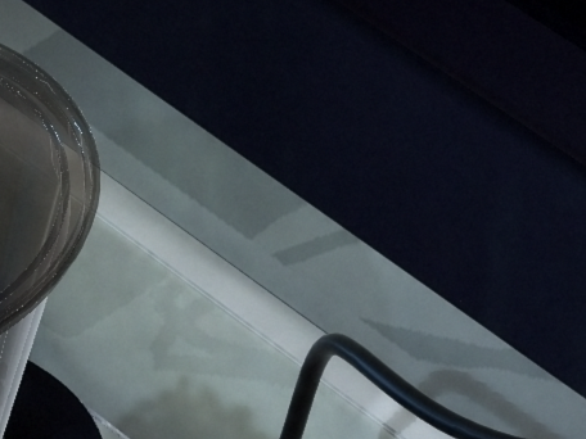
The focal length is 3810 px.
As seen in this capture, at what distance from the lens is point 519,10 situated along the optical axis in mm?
512

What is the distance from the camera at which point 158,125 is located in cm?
126.1

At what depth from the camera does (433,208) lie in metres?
0.52

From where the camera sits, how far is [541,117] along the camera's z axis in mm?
497

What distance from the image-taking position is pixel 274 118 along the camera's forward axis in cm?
54.2

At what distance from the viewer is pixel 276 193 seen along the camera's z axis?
4.021 ft

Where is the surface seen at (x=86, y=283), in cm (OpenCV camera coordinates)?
(-7.2, 2.2, 132.2)

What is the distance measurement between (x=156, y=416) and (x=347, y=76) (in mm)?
817

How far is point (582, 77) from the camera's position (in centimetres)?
50.2

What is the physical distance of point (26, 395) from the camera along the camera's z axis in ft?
3.47

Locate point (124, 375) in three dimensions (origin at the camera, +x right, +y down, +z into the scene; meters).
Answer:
(-0.059, 0.055, 1.335)

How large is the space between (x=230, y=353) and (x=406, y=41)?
765 mm

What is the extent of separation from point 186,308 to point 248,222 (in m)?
0.05

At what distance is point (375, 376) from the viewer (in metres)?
1.05

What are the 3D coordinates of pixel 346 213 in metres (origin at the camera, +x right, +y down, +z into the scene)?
(0.008, -0.001, 0.540)
